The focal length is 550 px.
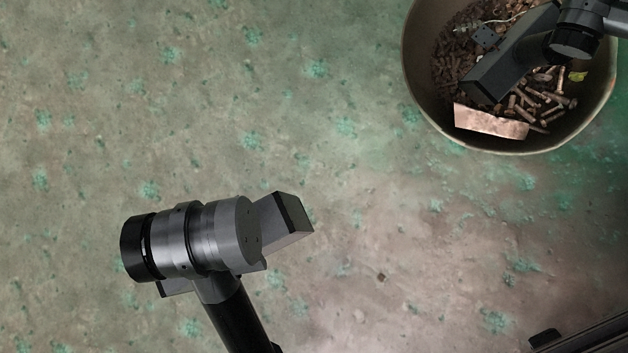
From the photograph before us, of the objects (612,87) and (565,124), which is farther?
(565,124)

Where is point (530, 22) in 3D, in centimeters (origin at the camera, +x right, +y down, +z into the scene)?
(29.3, -20.9, 74.0)

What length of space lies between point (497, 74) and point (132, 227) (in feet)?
1.785

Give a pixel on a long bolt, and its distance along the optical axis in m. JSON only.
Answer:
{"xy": [553, 97], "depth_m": 0.896}

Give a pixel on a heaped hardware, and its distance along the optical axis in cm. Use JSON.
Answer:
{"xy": [438, 49], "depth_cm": 96.1}

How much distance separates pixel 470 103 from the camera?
94.8cm

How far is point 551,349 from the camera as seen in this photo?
0.654m

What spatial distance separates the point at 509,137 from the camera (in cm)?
90.4

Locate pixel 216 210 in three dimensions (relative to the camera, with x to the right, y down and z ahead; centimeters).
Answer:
(-6.8, 2.4, 37.8)

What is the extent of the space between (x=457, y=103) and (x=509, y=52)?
184 millimetres

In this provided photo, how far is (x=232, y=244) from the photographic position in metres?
0.368

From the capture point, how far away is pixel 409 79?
0.916 m

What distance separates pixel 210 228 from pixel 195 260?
1.06 inches

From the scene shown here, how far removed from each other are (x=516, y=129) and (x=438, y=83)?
0.504 ft

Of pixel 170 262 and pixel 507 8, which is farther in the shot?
pixel 507 8

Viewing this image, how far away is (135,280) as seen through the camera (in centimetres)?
39.4

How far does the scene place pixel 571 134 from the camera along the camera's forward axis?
0.835 metres

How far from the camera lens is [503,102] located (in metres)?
0.933

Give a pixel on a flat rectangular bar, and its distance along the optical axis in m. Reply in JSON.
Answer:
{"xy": [493, 126], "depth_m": 0.908}

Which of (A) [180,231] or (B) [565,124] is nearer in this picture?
(A) [180,231]
